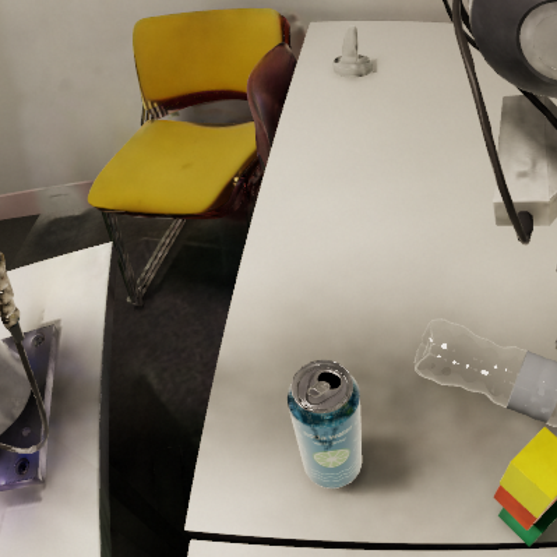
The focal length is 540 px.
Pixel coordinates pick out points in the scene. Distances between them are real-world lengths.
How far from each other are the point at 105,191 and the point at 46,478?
39.15 inches

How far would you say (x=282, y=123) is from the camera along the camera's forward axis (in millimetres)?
1110

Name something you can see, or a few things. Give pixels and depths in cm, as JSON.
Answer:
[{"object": "yellow block", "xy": [542, 472], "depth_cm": 38.5}, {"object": "white stand", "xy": [362, 64], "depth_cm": 123.5}, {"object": "yellow chair", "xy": [186, 60], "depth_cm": 157.1}, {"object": "clear plastic bottle", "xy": [532, 376], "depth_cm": 53.8}, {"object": "blue can", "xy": [338, 432], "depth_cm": 45.5}]

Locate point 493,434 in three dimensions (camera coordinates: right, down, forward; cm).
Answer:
(24.9, 17.7, 56.9)

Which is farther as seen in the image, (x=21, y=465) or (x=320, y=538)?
(x=21, y=465)

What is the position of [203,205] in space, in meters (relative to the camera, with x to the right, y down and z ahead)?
(-0.187, -0.182, 1.330)

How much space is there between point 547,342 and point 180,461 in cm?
103.8

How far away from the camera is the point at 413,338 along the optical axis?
681 mm

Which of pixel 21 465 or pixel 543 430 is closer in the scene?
pixel 543 430

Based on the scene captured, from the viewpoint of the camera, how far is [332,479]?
1.731 feet

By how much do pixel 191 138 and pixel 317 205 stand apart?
0.88 m

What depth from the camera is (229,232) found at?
2.04 metres

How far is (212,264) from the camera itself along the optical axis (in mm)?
1925

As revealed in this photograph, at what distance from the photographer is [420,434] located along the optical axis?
58.4cm

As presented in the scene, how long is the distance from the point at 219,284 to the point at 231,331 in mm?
1128

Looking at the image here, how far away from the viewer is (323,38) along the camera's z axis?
144.9cm

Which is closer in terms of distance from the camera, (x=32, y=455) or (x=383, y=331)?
(x=32, y=455)

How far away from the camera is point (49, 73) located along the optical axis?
185.1 centimetres
